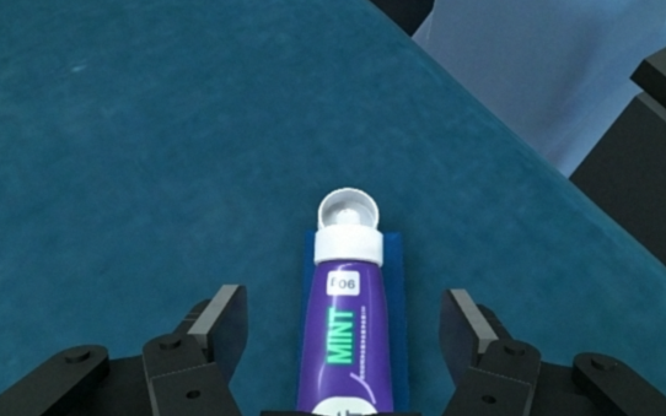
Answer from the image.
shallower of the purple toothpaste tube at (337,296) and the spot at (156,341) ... the spot at (156,341)
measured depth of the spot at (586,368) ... 9.7 centimetres
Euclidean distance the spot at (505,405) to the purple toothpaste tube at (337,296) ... 12.1 centimetres
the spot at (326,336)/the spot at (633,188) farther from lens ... the spot at (633,188)
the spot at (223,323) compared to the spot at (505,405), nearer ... the spot at (505,405)
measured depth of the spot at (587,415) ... 9.6 centimetres
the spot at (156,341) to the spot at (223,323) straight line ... 1.9 centimetres
